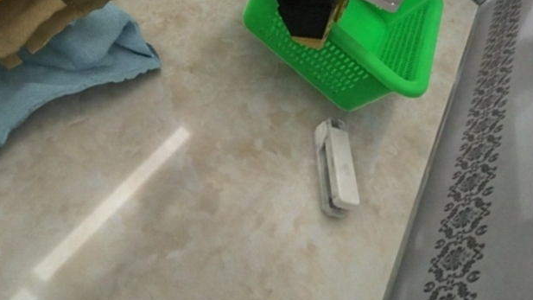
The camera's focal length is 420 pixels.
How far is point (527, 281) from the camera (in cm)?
35.3
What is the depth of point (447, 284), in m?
0.431
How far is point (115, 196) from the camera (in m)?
0.421
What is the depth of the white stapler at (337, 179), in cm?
53.0
